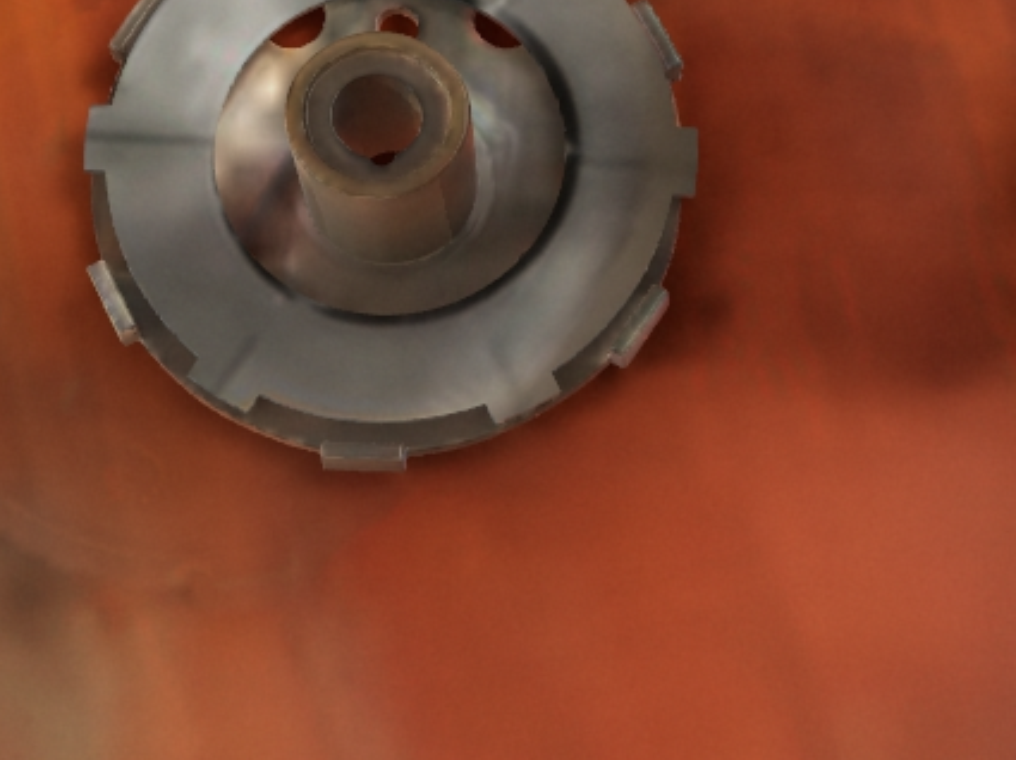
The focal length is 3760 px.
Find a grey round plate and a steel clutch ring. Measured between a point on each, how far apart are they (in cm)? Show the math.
Grey round plate: pixel (311, 99), depth ≈ 53.1 cm
Steel clutch ring: pixel (173, 139), depth ≈ 55.8 cm
Difference in the image plane ≈ 2.2 cm
Depth difference = 55.8 − 53.1 = 2.7 cm
Distance = √(difference in the image plane² + depth difference²) = √(2.2² + 2.7²) = 3.5 cm
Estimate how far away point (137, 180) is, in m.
0.556
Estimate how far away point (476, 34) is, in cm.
56.3
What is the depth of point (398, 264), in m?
0.551
